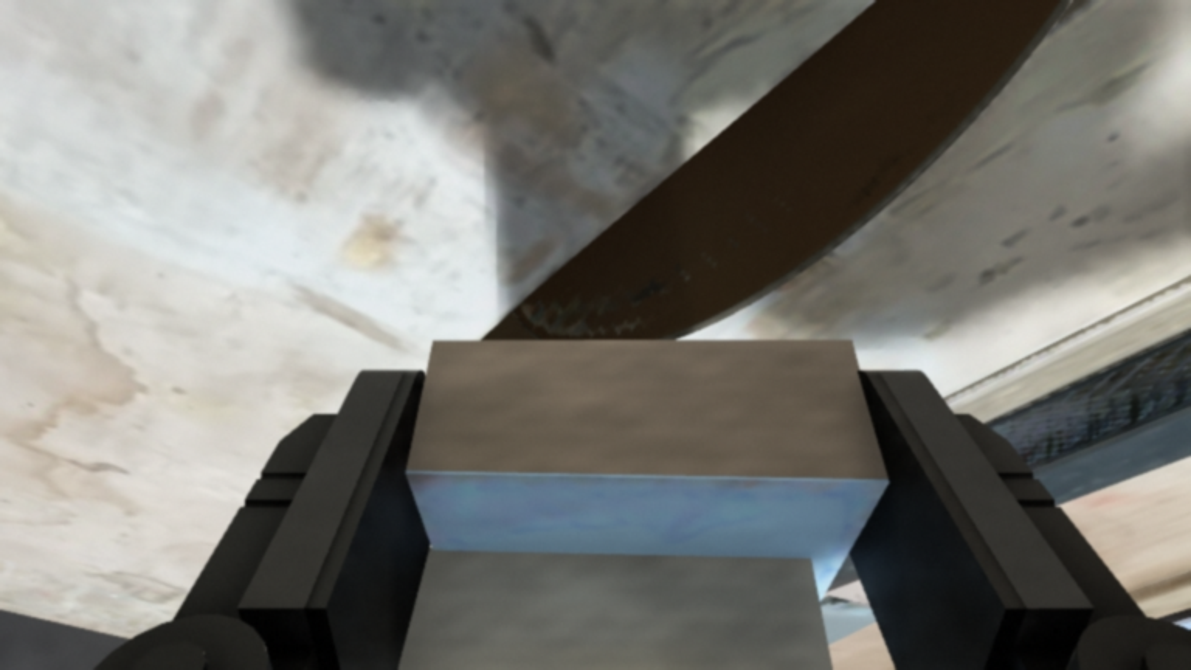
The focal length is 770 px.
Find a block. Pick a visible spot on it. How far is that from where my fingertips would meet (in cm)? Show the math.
Where the fingertips would meet: at (639, 452), depth ≈ 9.2 cm
Block: at (760, 464), depth ≈ 8.1 cm
Ahead = object depth − fingertip depth = 8.1 − 9.2 = -1.1 cm
Right of the fingertips ≈ 1.2 cm
Down from the fingertips ≈ 0.0 cm
Straight-line distance = √(ahead² + right² + down²) = √((-1.1)² + 1.2² + 0.0²) = 1.6 cm
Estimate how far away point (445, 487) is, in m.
0.08
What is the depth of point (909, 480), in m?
0.07
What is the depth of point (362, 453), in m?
0.07
